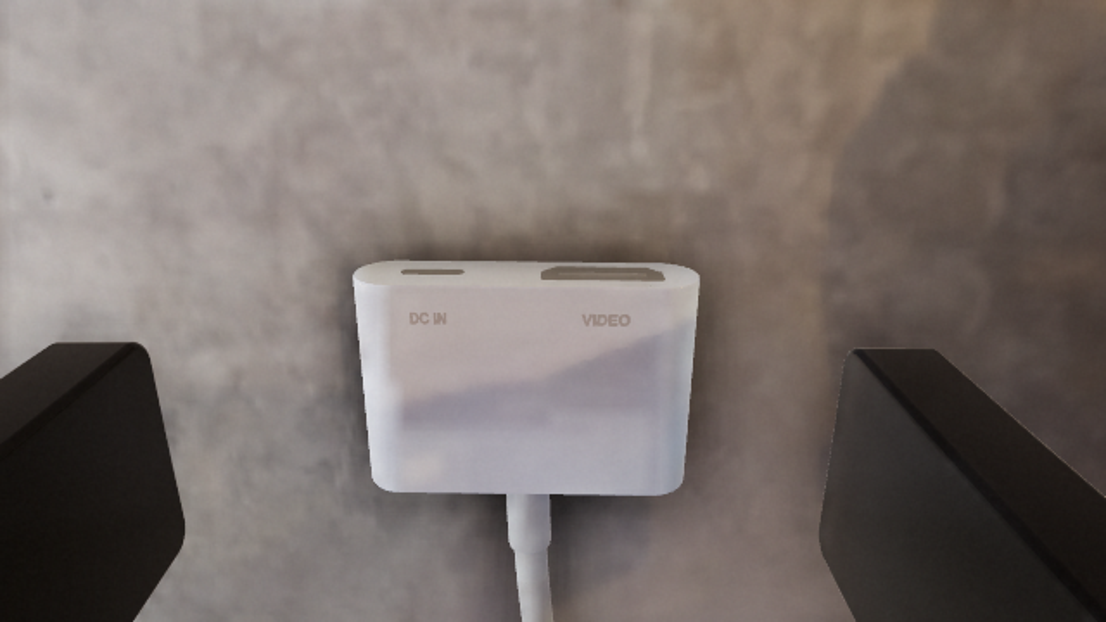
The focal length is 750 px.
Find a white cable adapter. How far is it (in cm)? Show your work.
Pixel: (555, 417)
Edges: (368, 439), (685, 443)
Size in the image = sqrt((685 - 368)^2 + (443 - 439)^2) = 317 px
Real size ≈ 3.6 cm
Distance = focal length * real size / size in the image = 750 * 3.6 / 317 = 8.5 cm
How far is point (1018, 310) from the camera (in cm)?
8.9
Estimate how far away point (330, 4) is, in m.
0.08
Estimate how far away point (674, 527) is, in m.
0.10
